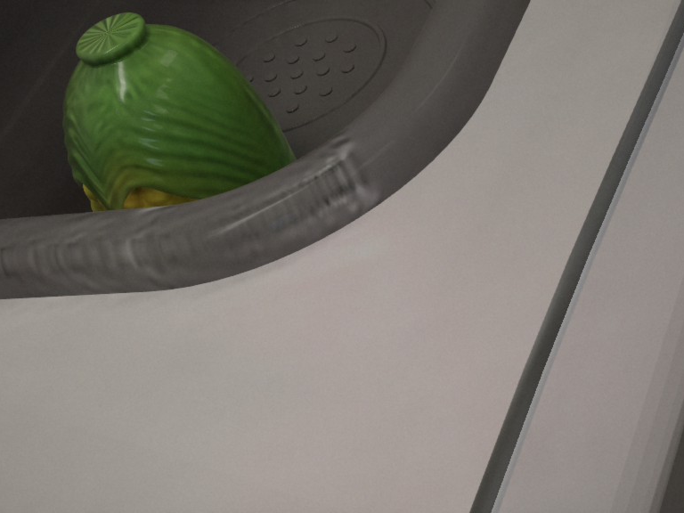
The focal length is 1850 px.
Prompt: i need the depth for point (442, 267)
Report lengths in cm. Number only.
Response: 24

Prompt: Depth to point (330, 225), please. Report lengths in cm. Number only.
Response: 25

Prompt: Which is the more distant of point (201, 151) and point (406, 307)?
Response: point (201, 151)

Prompt: I need to know which of point (614, 16) and point (339, 399) is farther from the camera.
Response: point (614, 16)

Prompt: How far from the camera would you say point (248, 321) is? Report lengths in cm. Number only.
Response: 24

